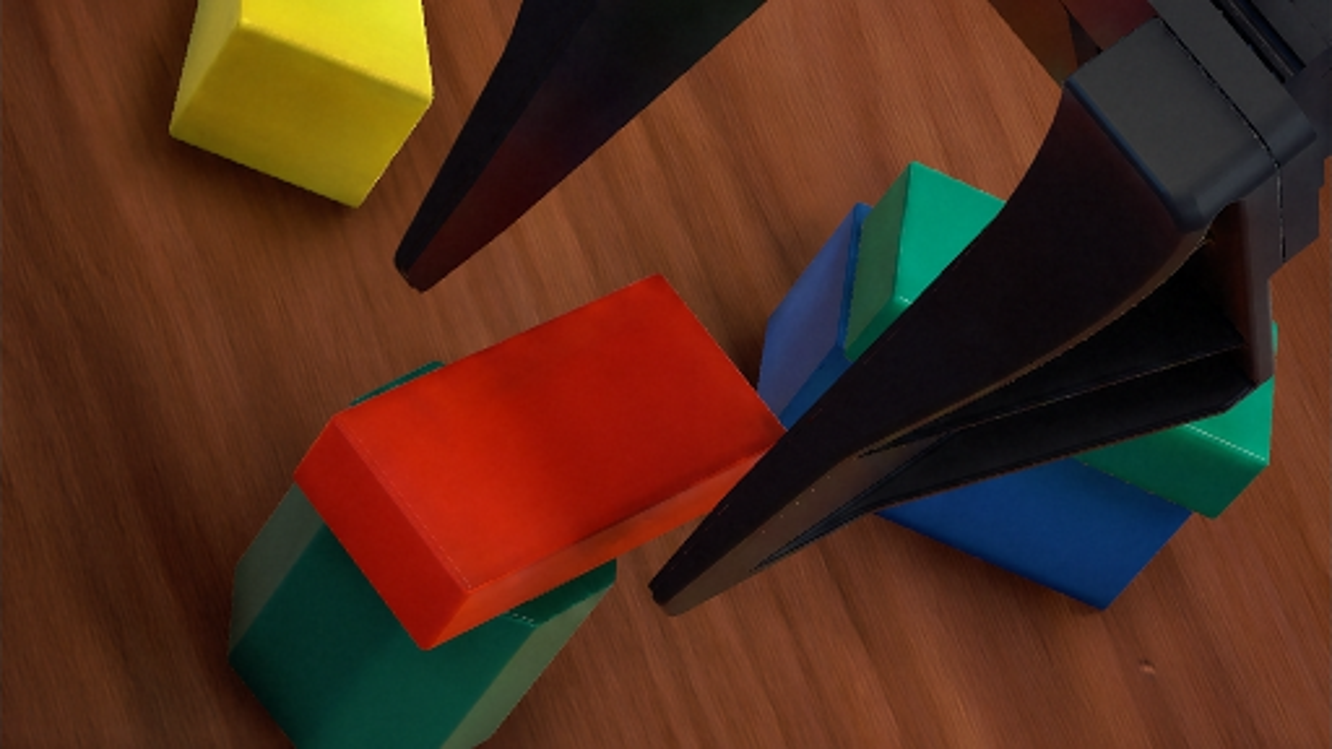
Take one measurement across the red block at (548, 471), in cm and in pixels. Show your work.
True size ≈ 3.1 cm
Edge pixels: (486, 345), (595, 566)
Size in pixels = √((595 − 486)² + (566 − 345)²) = 246 px
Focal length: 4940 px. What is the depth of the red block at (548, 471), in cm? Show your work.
Depth = focal length × true size / size in pixels = 4940 × 3.1 / 246 = 62.3 cm
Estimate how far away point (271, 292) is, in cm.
68.8
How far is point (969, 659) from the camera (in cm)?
70.7
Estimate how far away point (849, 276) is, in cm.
69.8
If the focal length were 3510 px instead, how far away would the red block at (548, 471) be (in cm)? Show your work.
Depth = focal length × true size / size in pixels = 3510 × 3.1 / 246 = 44.2 cm
